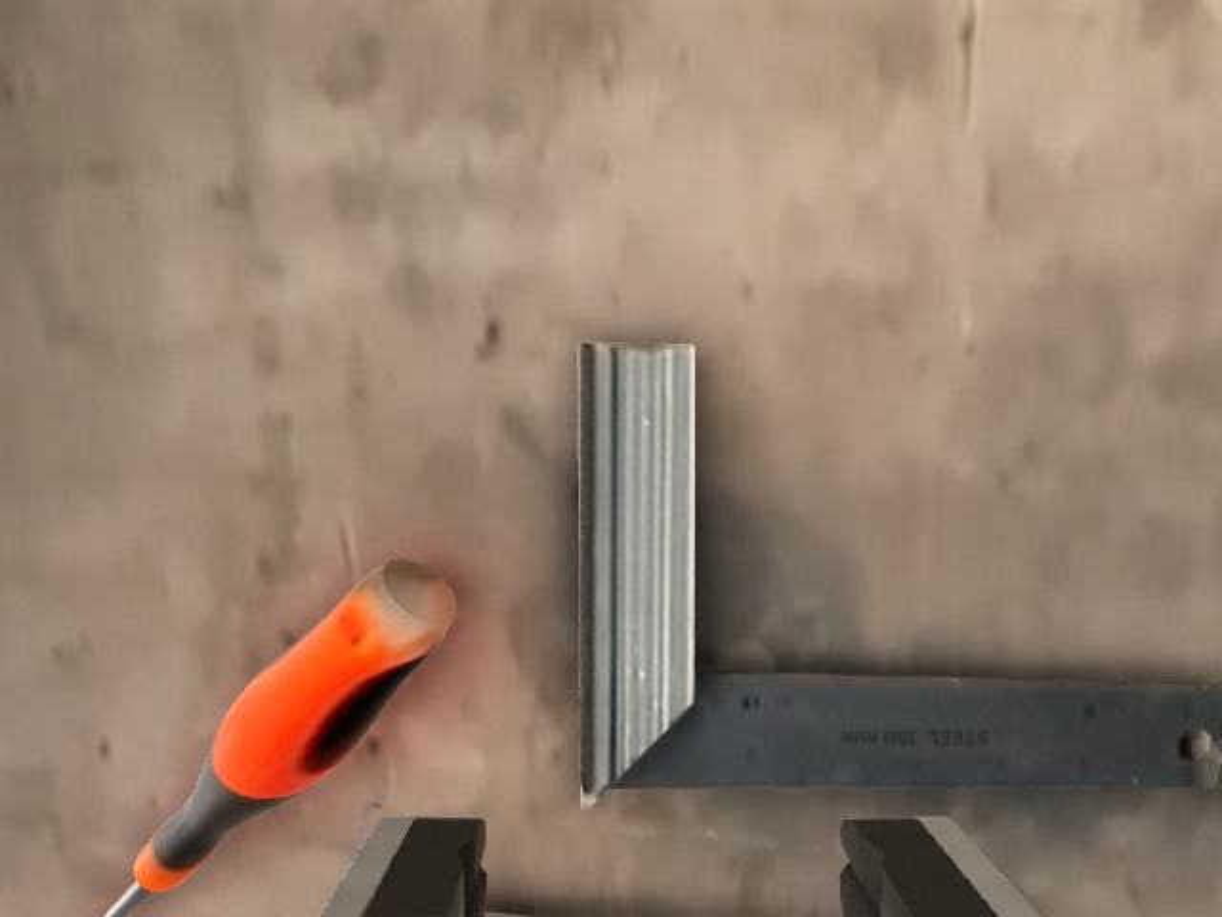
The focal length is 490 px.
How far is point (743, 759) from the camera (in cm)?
14.6
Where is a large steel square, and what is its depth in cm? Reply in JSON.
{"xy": [638, 608], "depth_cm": 13.7}
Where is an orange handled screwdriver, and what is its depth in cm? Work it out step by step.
Pixel: (352, 658)
Endpoints: (233, 707), (312, 786)
Size in pixels = sqrt((312 - 233)**2 + (786 - 707)**2) = 112 px
Physical size ~ 2.9 cm
Depth = focal length * physical size / size in pixels = 490 * 2.9 / 112 = 12.7 cm
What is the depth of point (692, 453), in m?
0.136
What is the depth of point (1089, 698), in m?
0.145
